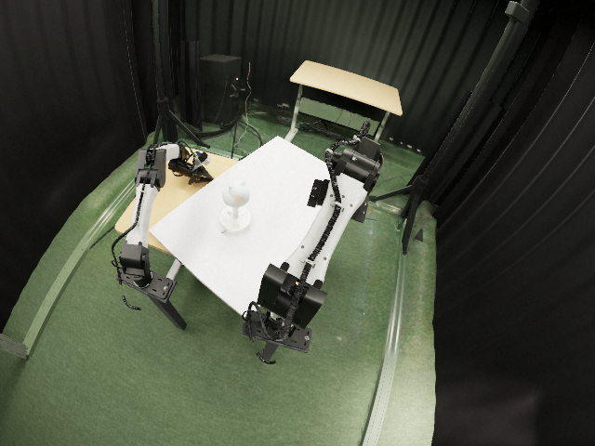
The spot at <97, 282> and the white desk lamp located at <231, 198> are 3.8 ft apart.
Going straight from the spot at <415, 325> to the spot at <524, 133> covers 4.4 ft.
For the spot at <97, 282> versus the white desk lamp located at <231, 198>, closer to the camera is the white desk lamp located at <231, 198>.
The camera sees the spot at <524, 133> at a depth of 3.4 ft.
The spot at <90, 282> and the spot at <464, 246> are 7.7 ft apart.
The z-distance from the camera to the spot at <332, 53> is 6.8 ft.
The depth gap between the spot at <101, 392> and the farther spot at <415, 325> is 1.8 ft.
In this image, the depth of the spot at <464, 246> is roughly 4.8 ft.
